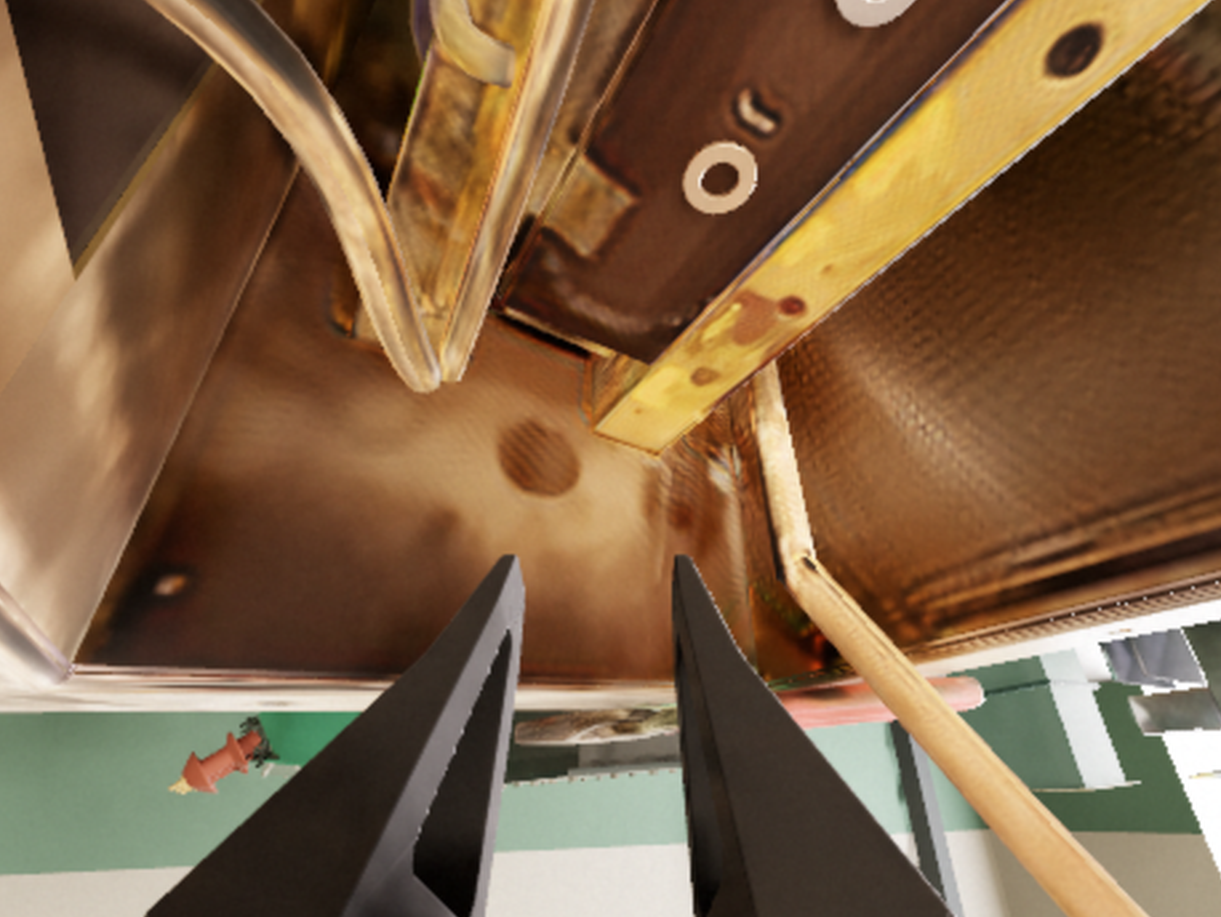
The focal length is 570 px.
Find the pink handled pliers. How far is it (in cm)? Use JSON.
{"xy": [617, 718], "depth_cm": 27.9}
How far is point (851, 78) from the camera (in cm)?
15.9
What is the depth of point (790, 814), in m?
0.064
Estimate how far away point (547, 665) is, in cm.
24.6
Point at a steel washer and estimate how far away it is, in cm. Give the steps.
Location: (878, 14)
Edges: (835, 1), (914, 1)
Span in the image = 914 − 835 = 79 px
True span ≈ 2.0 cm
Distance from the camera = focal length × true span / span in the image = 570 × 2.0 / 79 = 14.4 cm
